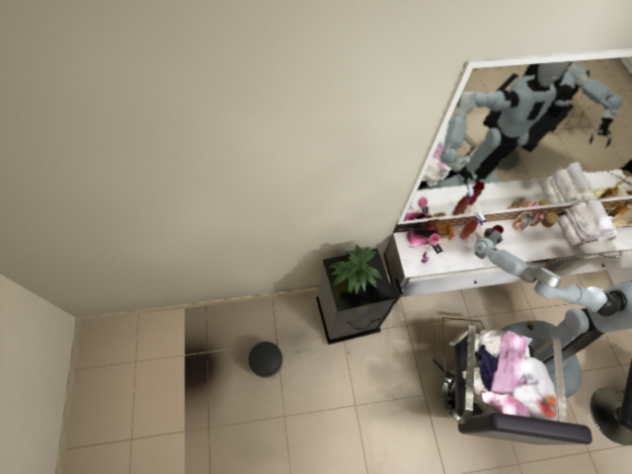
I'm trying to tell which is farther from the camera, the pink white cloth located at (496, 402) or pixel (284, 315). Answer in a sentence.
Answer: Pixel (284, 315) is the farther one.
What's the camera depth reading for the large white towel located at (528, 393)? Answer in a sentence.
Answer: It's roughly 2.32 m from the lens.
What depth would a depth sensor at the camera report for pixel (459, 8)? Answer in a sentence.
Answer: Its depth is about 1.23 m.
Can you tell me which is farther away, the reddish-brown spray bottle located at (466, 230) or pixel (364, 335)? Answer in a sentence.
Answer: That would be pixel (364, 335).
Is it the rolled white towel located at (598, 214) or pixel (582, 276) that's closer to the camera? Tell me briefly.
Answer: Should be the rolled white towel located at (598, 214).
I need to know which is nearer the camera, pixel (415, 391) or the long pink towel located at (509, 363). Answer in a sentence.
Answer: That's the long pink towel located at (509, 363).
